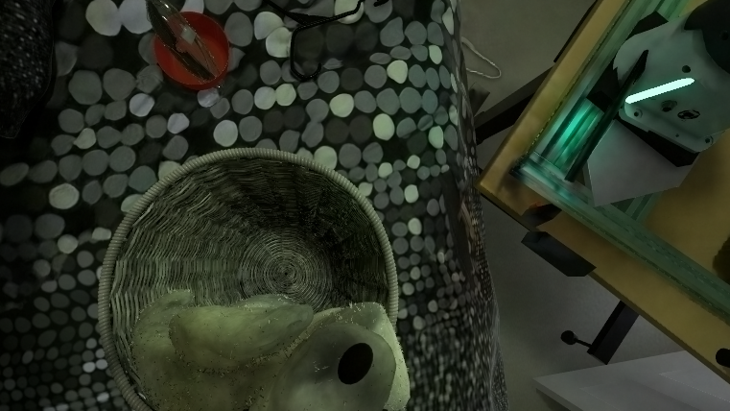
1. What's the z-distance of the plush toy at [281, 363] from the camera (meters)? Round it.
0.15m
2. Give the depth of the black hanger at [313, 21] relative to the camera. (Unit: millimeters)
561mm
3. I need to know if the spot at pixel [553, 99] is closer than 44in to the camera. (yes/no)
yes
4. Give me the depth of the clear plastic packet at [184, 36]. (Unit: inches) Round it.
18in
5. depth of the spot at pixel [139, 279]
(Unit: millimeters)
278mm
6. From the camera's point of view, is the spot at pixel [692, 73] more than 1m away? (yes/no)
no
